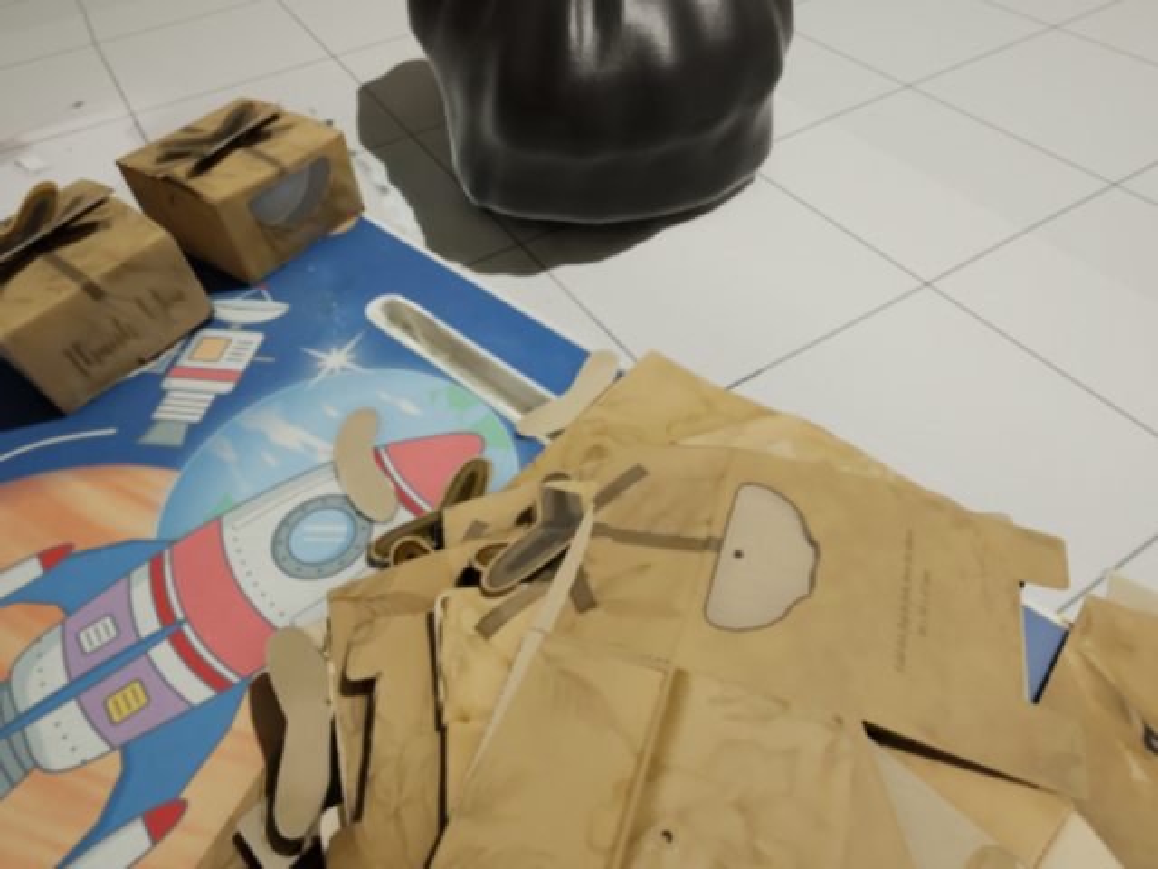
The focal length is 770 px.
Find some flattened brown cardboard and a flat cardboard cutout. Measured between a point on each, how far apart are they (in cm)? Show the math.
Flattened brown cardboard: pixel (748, 569), depth ≈ 21.8 cm
Flat cardboard cutout: pixel (303, 750), depth ≈ 22.1 cm
Difference in the image plane ≈ 13.8 cm
Depth difference = 22.1 − 21.8 = 0.3 cm
Total distance = √(difference in the image plane² + depth difference²) = √(13.8² + 0.3²) = 13.8 cm
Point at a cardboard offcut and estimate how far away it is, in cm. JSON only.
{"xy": [364, 426], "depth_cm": 32.9}
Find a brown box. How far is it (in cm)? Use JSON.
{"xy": [73, 317], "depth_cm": 32.7}
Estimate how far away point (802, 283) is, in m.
0.788
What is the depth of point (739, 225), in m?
0.859
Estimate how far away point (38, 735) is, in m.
0.251
